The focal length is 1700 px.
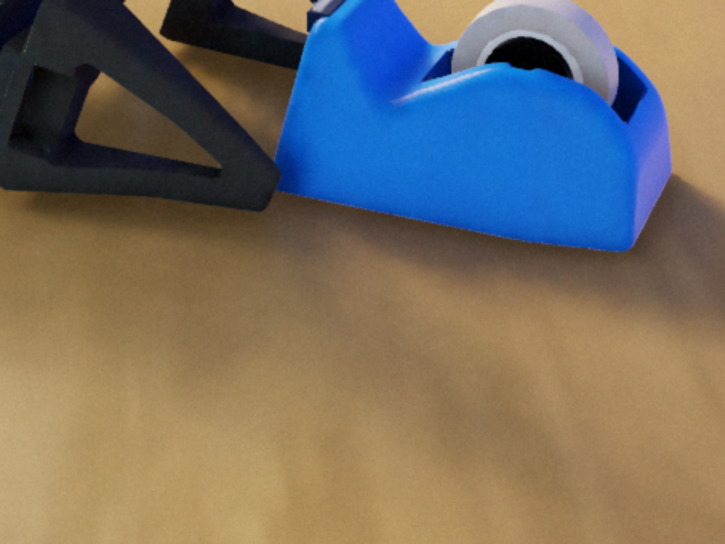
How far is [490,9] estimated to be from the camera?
461 mm

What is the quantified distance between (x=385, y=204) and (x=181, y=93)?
6.5 centimetres

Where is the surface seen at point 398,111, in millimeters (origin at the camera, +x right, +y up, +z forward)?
(10, 44, 465)

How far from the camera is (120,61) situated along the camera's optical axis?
0.448 meters

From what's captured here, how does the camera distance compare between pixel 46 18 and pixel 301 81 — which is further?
pixel 301 81

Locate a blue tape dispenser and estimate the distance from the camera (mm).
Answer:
(481, 157), 460 mm

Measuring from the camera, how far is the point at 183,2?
21.83 inches

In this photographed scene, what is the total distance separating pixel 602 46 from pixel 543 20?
17 mm

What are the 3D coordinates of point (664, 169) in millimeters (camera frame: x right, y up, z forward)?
(85, 29, 484)

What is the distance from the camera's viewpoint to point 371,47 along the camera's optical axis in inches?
18.72

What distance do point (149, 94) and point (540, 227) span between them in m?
0.111

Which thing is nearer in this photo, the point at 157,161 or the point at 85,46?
the point at 85,46

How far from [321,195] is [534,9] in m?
0.079

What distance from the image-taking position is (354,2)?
18.81 inches

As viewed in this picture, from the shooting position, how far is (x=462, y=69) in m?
0.472

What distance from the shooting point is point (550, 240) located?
0.460m

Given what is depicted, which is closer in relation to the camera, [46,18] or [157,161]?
[46,18]

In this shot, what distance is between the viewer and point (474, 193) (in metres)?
0.463
